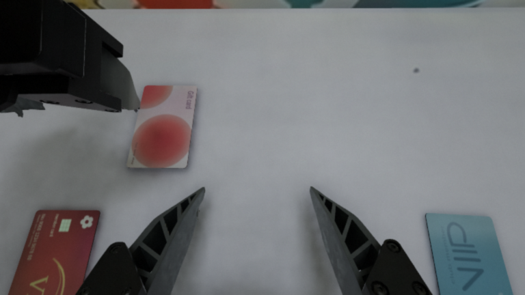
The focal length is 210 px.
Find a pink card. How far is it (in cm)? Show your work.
Location: (159, 107)
Opposite edges: (136, 123), (192, 130)
Size in pixels = √((192 − 136)² + (130 − 123)²) = 56 px
Physical size ≈ 5.5 cm
Distance from the camera = focal length × physical size ÷ size in pixels = 210 × 5.5 ÷ 56 = 20.6 cm
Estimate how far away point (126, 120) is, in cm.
20.3
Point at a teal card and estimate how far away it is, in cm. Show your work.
Location: (461, 272)
Opposite edges: (433, 260), (500, 248)
Size in pixels = √((500 − 433)² + (260 − 248)²) = 68 px
Physical size ≈ 5.6 cm
Distance from the camera = focal length × physical size ÷ size in pixels = 210 × 5.6 ÷ 68 = 17.3 cm
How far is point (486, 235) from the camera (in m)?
0.167
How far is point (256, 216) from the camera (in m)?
0.174
